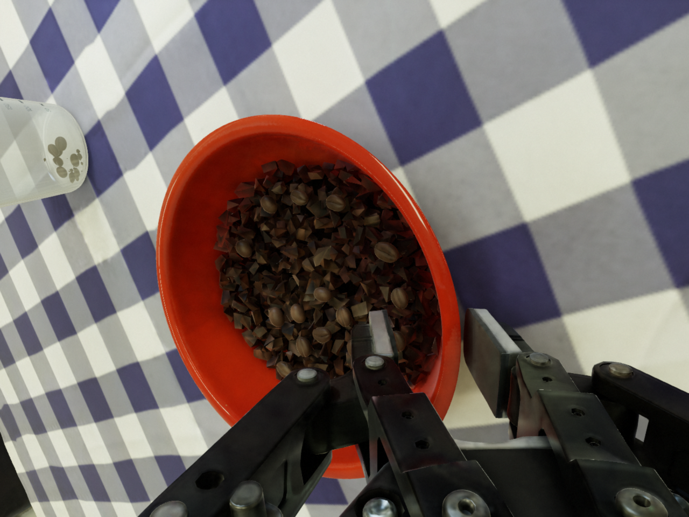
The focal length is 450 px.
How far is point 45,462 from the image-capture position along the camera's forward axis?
540 millimetres

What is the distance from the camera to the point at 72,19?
12.23 inches

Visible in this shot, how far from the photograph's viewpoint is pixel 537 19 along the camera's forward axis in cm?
16.9

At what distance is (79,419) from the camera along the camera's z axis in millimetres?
462

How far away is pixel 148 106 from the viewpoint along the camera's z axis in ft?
0.959

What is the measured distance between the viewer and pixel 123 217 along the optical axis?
0.336 metres

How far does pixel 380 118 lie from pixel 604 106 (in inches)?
3.59

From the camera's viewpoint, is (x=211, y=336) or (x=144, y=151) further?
(x=144, y=151)

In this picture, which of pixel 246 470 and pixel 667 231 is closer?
pixel 246 470

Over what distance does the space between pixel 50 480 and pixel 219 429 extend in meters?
0.364

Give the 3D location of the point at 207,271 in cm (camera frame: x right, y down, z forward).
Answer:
(-7.6, 0.7, 25.0)

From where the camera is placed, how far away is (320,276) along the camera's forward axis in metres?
0.216

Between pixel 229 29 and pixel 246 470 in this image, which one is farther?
pixel 229 29

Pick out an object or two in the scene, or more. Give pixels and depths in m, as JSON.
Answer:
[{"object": "red bowl", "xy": [185, 284], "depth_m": 0.243}, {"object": "coffee bean", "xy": [383, 254], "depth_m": 0.190}]

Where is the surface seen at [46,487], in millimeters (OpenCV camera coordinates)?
(-371, 284, 560)

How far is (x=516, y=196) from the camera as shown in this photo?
18.8cm

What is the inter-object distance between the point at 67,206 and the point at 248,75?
0.743ft

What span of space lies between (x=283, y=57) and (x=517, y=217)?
140 mm
